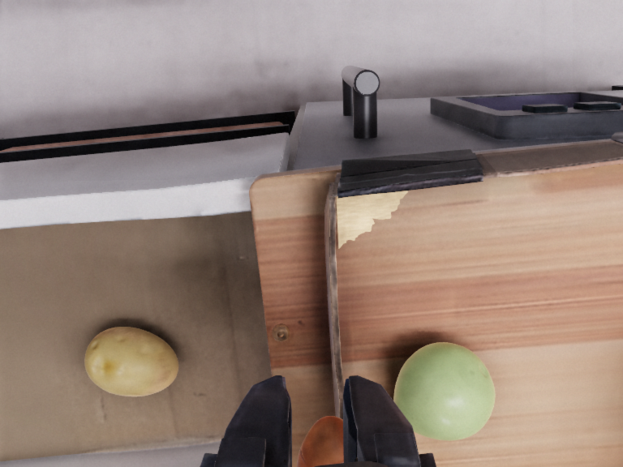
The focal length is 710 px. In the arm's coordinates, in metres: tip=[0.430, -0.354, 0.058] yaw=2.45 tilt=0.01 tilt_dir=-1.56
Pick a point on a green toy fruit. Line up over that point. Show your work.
Green toy fruit: at (454, 404)
Spot straight below the gripper: (317, 334)
Error right in the image ≈ 0.046 m
Error up in the image ≈ -0.012 m
Image right, in the arm's axes = (cos(yaw), sin(yaw)) = (cos(2.45), sin(2.45)) = (-0.770, 0.638)
Image up, in the arm's axes = (-sin(yaw), cos(yaw)) = (-0.638, -0.770)
Move = error right * image right + error up * image up = 0.046 * (-0.770, 0.638) + (-0.012) * (-0.638, -0.770) = (-0.028, 0.039) m
Target = tip + move = (0.430, -0.354) + (-0.028, 0.039) = (0.402, -0.315) m
Distance to move = sqrt((-0.028)^2 + 0.039^2) = 0.048 m
Lined up already (within 0.02 m)? 0.048 >= 0.02, so no
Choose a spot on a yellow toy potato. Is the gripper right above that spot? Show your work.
Yellow toy potato: at (138, 351)
Spot straight below the gripper: (317, 334)
Error right in the image ≈ -0.088 m
Error up in the image ≈ -0.038 m
Image right, in the arm's axes = (cos(yaw), sin(yaw)) = (cos(2.45), sin(2.45)) = (-0.770, 0.638)
Image up, in the arm's axes = (-sin(yaw), cos(yaw)) = (-0.638, -0.770)
Move = error right * image right + error up * image up = -0.088 * (-0.770, 0.638) + (-0.038) * (-0.638, -0.770) = (0.092, -0.027) m
Target = tip + move = (0.430, -0.354) + (0.092, -0.027) = (0.522, -0.381) m
Distance to move = sqrt(0.092^2 + (-0.027)^2) = 0.096 m
Lined up (within 0.02 m)? 0.096 >= 0.02, so no
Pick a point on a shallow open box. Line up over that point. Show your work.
Shallow open box: at (397, 176)
Spot straight below the gripper: (317, 334)
Error right in the image ≈ 0.027 m
Error up in the image ≈ 0.064 m
Image right, in the arm's axes = (cos(yaw), sin(yaw)) = (cos(2.45), sin(2.45)) = (-0.770, 0.638)
Image up, in the arm's axes = (-sin(yaw), cos(yaw)) = (-0.638, -0.770)
Move = error right * image right + error up * image up = 0.027 * (-0.770, 0.638) + 0.064 * (-0.638, -0.770) = (-0.062, -0.032) m
Target = tip + move = (0.430, -0.354) + (-0.062, -0.032) = (0.368, -0.386) m
Distance to move = sqrt((-0.062)^2 + (-0.032)^2) = 0.070 m
Lined up already (within 0.02 m)? 0.070 >= 0.02, so no
